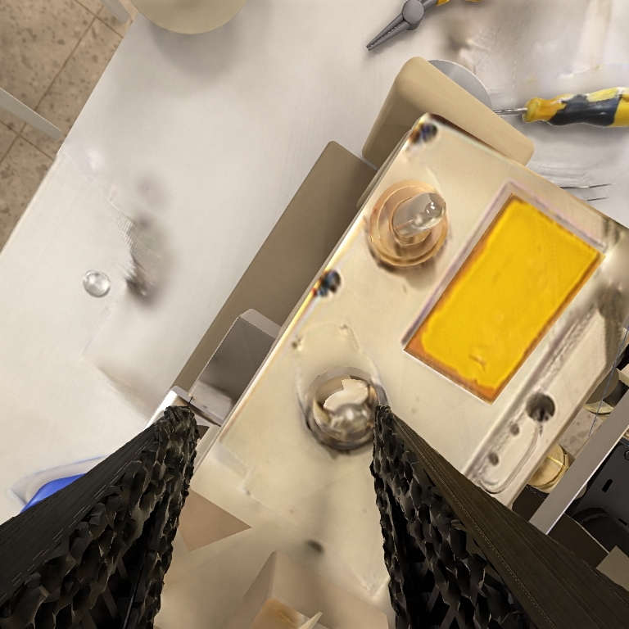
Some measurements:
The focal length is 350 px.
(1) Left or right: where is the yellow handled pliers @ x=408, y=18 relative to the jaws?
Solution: Hmm, right.
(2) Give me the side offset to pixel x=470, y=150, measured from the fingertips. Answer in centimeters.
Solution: That's 5.9 cm right.
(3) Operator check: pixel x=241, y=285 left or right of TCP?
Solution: Pixel x=241, y=285? left.
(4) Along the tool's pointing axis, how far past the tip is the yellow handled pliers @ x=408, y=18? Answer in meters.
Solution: Something like 0.311 m.
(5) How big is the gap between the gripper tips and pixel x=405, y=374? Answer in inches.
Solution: Distance is 1.8 in.
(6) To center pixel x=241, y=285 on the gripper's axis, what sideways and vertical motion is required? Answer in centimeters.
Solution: You'd move 5.1 cm left and 5.8 cm down.
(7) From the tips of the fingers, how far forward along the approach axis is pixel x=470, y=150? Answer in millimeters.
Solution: 49 mm along the approach axis.
